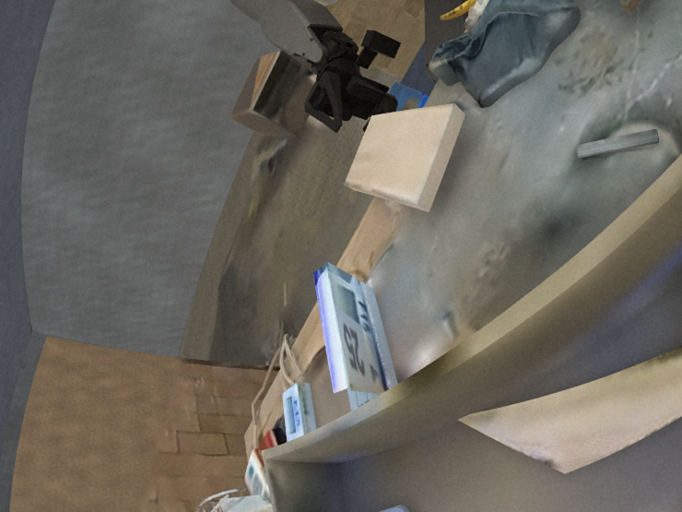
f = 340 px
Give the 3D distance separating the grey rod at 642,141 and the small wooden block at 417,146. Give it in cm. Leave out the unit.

18.6

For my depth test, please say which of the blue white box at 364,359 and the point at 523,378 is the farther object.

blue white box at 364,359

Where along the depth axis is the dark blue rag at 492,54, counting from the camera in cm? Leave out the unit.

24.5

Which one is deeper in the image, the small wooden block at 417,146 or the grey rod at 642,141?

small wooden block

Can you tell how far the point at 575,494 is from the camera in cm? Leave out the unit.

13.7

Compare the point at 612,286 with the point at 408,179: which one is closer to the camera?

point at 612,286

